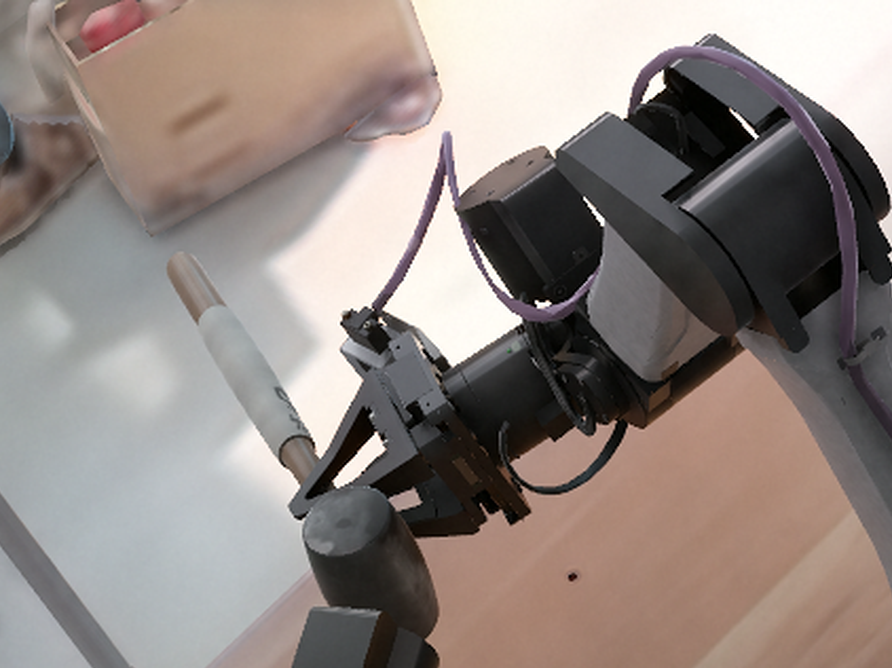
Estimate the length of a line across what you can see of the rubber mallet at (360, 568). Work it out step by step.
Physical span ≈ 5.3 cm
Edges: (320, 589), (416, 541)
Apparent span = √((416 − 320)² + (589 − 541)²) = 107 px
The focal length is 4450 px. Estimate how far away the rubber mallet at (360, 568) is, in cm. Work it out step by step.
Distance = focal length × physical span ÷ apparent span = 4450 × 5.3 ÷ 107 = 220.4 cm
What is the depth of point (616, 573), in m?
2.376
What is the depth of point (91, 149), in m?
3.868
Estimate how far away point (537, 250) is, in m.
2.199
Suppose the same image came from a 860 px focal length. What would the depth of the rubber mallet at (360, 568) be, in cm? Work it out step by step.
Distance = focal length × physical span ÷ apparent span = 860 × 5.3 ÷ 107 = 42.6 cm
